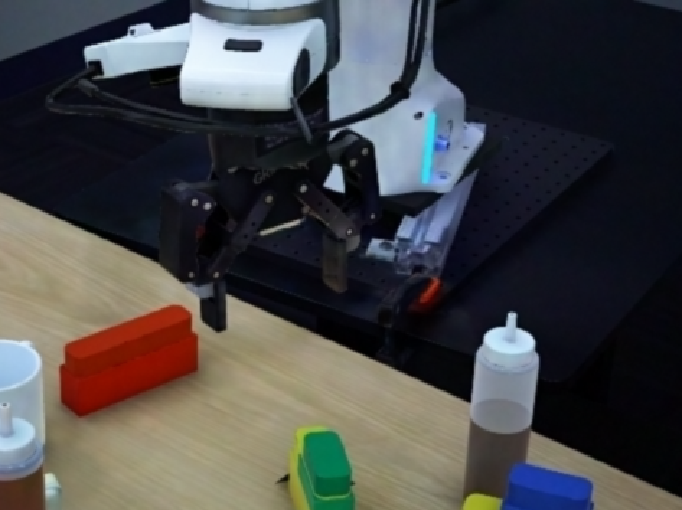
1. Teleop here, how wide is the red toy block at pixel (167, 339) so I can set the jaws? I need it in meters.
0.06
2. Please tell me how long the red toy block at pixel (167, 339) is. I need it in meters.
0.13
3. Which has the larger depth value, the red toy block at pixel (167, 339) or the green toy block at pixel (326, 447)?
red toy block
